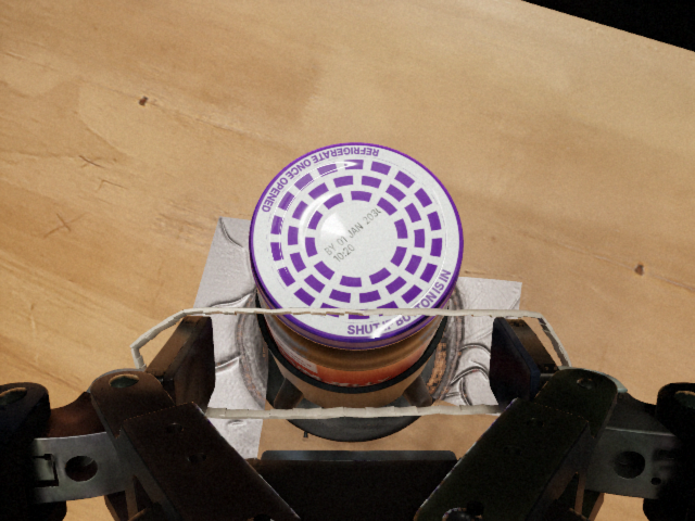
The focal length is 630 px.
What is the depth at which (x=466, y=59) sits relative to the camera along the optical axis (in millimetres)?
375

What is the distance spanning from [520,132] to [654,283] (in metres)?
0.110

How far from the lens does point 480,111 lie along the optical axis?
1.192 feet

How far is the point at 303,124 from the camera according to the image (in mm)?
360

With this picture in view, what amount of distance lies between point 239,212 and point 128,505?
0.807 feet

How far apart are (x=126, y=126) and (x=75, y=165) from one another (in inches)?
1.41

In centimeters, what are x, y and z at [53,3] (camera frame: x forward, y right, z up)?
(38.7, -18.2, 15.9)

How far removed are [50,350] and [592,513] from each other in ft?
0.916

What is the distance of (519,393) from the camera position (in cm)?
14.1

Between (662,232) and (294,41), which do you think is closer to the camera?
(662,232)

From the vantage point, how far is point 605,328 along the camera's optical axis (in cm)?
32.1

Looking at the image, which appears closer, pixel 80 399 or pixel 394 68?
pixel 80 399

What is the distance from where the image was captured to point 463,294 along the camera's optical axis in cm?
32.7

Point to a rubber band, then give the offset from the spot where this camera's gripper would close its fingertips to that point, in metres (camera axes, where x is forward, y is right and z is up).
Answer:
[565,356], offset (-0.016, 0.054, -0.003)

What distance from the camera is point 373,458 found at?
100 millimetres

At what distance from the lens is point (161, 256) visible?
33.3cm

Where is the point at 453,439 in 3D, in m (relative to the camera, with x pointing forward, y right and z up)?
(0.303, 0.051, -0.086)

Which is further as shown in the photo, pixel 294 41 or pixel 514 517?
pixel 294 41
